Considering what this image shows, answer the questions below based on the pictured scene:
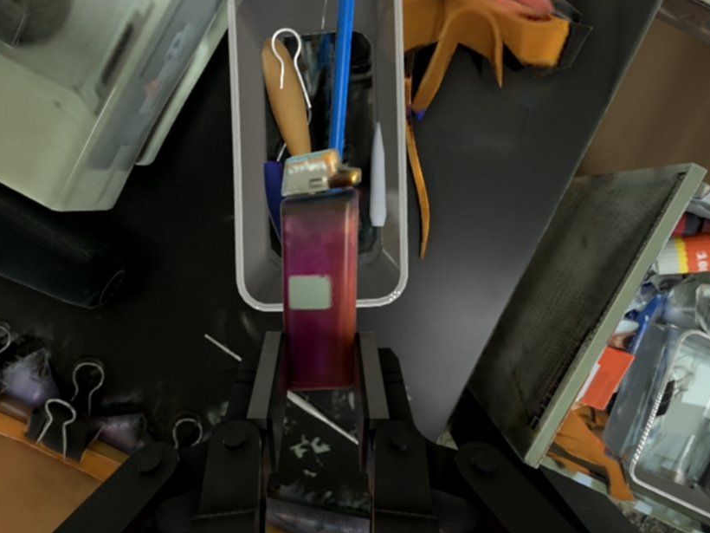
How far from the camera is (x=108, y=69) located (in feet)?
0.507

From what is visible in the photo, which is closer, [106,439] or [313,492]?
[106,439]

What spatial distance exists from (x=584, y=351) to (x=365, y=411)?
0.344m

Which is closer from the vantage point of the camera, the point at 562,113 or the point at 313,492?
the point at 562,113

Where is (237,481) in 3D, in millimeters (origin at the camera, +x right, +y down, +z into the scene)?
(-26, 46, 91)

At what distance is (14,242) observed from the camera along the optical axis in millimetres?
195

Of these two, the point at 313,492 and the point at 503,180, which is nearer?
the point at 503,180

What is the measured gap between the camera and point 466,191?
24.6cm

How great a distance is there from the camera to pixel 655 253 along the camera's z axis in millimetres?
376

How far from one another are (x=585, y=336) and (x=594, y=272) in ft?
0.225

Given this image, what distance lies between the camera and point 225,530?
0.254 feet

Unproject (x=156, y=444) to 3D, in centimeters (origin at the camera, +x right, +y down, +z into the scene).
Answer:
(-4.8, 4.2, 9.7)

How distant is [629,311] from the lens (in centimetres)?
46.7

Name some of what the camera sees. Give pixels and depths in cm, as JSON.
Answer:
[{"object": "orange fabric scraps", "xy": [469, 17], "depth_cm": 21.5}, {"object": "purple lighter", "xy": [327, 249], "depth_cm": 12.2}]

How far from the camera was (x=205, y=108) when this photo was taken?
0.752 ft

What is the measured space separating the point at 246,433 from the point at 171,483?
1.9cm

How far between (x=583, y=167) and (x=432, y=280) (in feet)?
3.165

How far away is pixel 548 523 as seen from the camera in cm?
8.8
